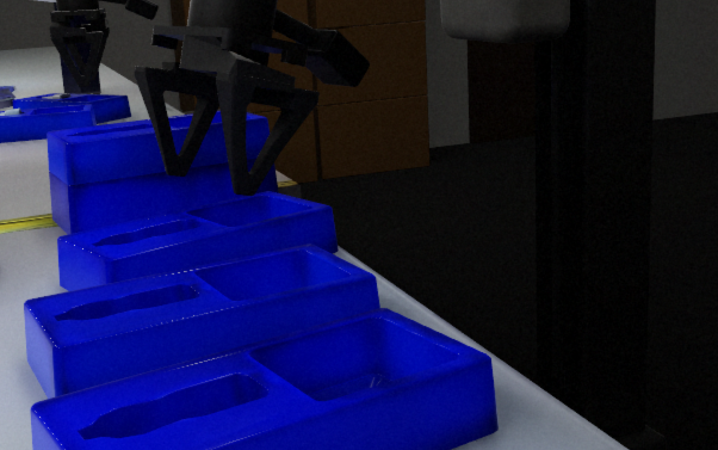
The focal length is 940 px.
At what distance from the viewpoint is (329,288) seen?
46.6cm

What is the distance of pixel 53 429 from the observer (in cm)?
32.9

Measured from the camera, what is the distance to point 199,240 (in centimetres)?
56.6

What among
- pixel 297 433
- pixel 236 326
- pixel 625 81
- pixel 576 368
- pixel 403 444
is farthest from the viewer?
pixel 576 368

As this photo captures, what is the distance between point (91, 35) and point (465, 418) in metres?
1.035

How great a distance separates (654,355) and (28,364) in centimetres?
196.1

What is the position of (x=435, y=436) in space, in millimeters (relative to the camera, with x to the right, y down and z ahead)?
(29, 80, 359)

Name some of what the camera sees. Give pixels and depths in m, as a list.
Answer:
- blue tray (85, 152): 0.697 m

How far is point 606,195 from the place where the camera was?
3.816 ft

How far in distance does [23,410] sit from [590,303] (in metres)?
0.890

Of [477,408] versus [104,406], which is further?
[477,408]

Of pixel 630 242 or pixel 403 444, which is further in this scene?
pixel 630 242

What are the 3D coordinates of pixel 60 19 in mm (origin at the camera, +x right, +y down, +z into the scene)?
(-402, -276, 1266)

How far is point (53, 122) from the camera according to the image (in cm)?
119.4

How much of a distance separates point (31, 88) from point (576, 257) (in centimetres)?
117.4

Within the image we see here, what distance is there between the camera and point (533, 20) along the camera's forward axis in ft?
3.395

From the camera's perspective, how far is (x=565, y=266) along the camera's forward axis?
1191mm

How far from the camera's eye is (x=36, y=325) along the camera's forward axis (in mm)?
439
